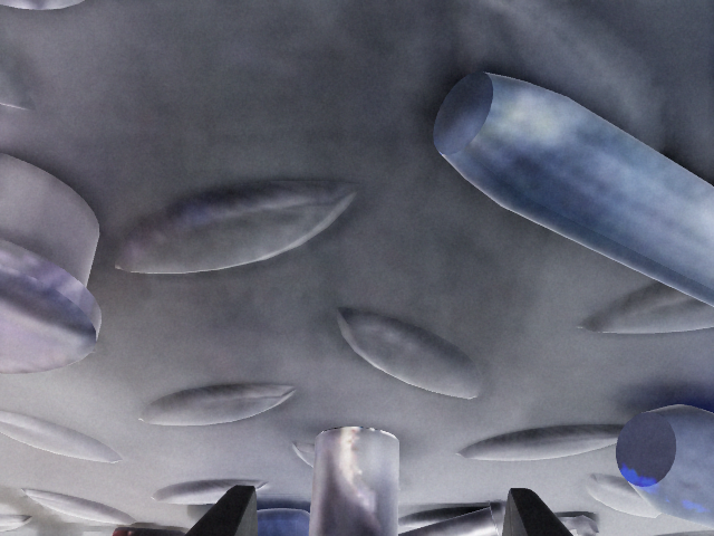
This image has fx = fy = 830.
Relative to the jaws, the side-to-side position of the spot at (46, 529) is 7.9 centimeters to the left.
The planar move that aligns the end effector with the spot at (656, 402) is 3.5 centimeters to the right and 1.7 centimeters up.
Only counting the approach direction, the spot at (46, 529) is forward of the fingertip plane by 5.7 centimeters.
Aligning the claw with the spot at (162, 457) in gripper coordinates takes 3.7 centimeters to the left and 1.1 centimeters down.
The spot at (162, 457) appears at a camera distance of 13.9 centimeters.
